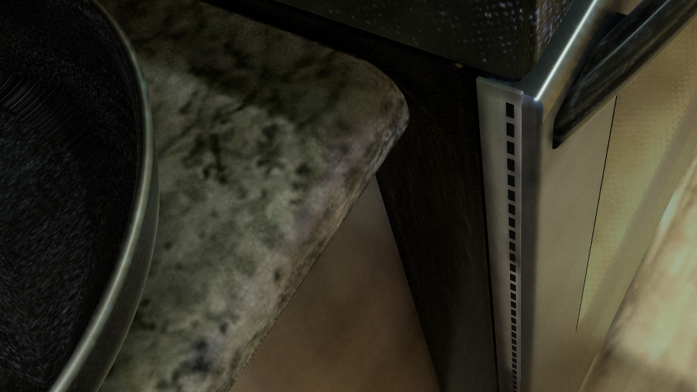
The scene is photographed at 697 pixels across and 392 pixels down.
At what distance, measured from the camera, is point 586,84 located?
11.84 inches

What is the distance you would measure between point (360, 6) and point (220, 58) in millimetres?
69

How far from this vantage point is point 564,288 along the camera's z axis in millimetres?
512

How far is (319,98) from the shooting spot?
0.978ft

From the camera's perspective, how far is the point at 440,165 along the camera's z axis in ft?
1.161

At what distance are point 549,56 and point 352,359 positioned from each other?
267 mm

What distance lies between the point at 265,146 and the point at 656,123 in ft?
1.379

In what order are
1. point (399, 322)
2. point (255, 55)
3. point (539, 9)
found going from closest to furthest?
point (539, 9), point (255, 55), point (399, 322)

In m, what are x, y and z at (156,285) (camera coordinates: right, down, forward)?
(-0.068, 0.032, 0.269)

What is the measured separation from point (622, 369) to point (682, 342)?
99 mm

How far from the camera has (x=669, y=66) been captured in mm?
532

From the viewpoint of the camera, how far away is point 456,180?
357 millimetres

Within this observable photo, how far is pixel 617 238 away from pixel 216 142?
1.628ft

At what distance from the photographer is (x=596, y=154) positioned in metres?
0.414

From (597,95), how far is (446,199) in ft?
0.330

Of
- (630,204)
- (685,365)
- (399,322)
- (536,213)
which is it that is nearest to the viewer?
(536,213)

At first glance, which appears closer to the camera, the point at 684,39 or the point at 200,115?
the point at 200,115

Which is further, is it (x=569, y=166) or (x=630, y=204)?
(x=630, y=204)

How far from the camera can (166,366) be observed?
0.833 feet

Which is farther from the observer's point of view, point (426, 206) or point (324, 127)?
point (426, 206)

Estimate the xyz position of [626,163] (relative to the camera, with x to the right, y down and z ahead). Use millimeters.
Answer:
(197, -23, 537)

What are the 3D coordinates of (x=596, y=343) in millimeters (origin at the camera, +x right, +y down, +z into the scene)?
(329, 197, 1006)

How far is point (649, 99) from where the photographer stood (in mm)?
511
